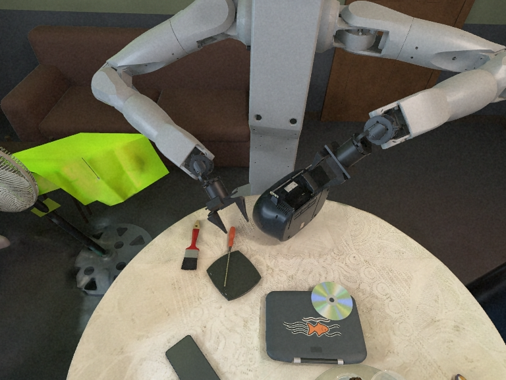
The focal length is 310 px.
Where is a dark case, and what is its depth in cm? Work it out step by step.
Location: (315, 334)
Edge pixels: (265, 327), (361, 327)
Span in pixels = 361 - 265 = 96 px
Physical span ≈ 26.6 cm
Depth = focal length * physical span / span in pixels = 310 * 26.6 / 96 = 85.9 cm
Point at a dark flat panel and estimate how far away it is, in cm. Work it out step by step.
Location: (248, 276)
Edge pixels: (216, 288), (250, 262)
Span in pixels = sqrt((250 - 216)^2 + (288 - 262)^2) = 43 px
Physical span ≈ 14.0 cm
Depth = focal length * physical span / span in pixels = 310 * 14.0 / 43 = 100.9 cm
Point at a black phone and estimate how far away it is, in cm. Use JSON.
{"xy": [188, 360], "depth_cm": 81.3}
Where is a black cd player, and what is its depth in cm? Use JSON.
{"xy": [282, 221], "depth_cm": 95.6}
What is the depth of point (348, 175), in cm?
77.7
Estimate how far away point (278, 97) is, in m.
0.996
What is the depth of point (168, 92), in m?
2.576
